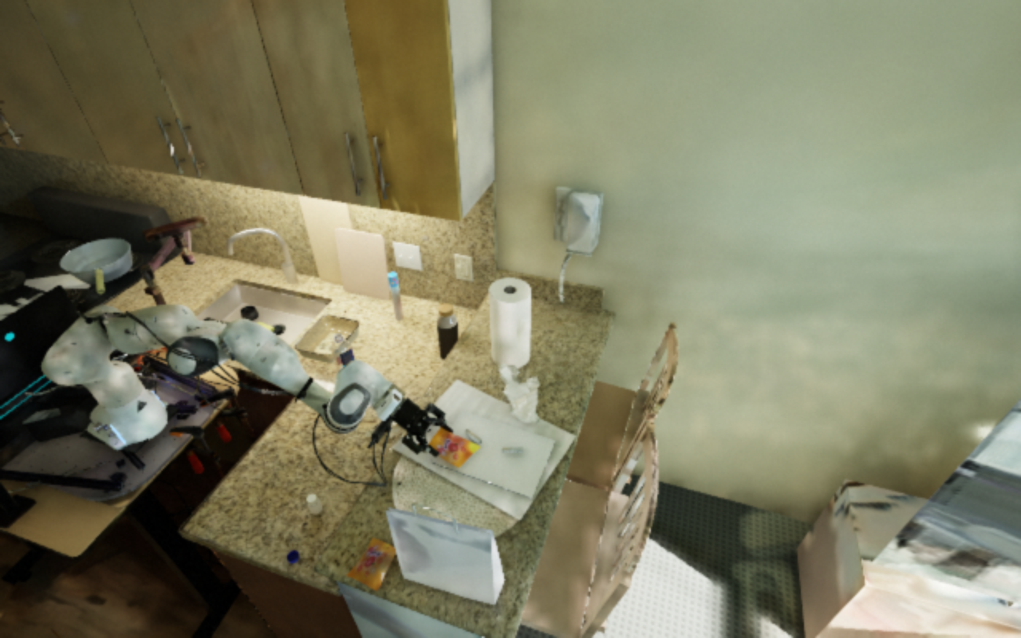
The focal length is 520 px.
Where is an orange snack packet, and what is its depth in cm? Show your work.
Location: (447, 445)
Edges: (432, 438), (470, 457)
Size in pixels = √((470 − 432)² + (457 − 438)²) = 42 px
True size ≈ 11.8 cm
Distance = focal length × true size / size in pixels = 520 × 11.8 / 42 = 146.1 cm
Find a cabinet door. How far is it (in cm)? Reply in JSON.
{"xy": [327, 104], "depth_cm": 148.3}
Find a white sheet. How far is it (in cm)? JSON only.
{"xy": [477, 399], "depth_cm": 163.8}
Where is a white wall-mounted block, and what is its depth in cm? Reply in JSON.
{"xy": [579, 208], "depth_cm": 170.0}
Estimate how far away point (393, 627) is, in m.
1.364
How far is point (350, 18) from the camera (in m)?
1.312
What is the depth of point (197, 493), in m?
2.475
